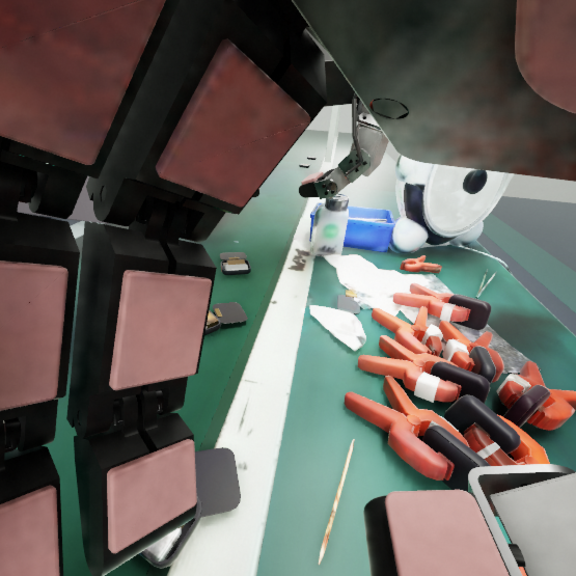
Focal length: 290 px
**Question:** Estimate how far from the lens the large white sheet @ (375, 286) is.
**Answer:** Close to 407 millimeters.

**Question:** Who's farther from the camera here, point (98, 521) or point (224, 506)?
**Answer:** Point (224, 506) is the farther one.

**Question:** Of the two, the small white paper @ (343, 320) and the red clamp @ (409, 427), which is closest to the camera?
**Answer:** The red clamp, by the look of it.

